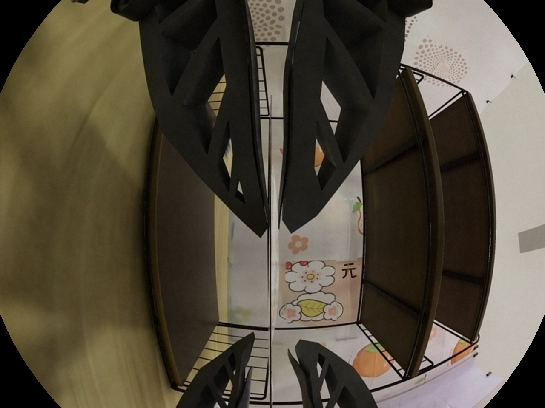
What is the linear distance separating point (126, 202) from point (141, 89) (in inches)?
4.10

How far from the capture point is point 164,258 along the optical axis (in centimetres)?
16.8

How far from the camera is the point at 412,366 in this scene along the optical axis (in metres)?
0.142

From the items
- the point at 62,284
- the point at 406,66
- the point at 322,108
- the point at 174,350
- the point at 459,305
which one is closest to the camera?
the point at 322,108

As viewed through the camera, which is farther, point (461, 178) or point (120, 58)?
point (461, 178)

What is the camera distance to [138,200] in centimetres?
15.4

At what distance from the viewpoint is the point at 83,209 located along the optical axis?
0.294ft

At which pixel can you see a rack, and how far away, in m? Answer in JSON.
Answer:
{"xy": [423, 160], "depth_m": 0.166}

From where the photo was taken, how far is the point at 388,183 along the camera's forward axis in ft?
0.852

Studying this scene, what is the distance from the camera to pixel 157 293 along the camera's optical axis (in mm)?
154

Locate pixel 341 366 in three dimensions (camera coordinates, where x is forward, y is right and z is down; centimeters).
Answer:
(6.6, 3.1, 7.2)

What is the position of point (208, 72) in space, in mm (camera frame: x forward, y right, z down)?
(36, -14, -29)

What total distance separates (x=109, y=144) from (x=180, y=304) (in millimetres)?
176

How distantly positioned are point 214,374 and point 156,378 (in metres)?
0.158

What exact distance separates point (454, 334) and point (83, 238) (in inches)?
18.48

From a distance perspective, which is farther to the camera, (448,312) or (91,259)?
(448,312)

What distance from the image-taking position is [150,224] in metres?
0.159

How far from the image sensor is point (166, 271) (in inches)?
6.69
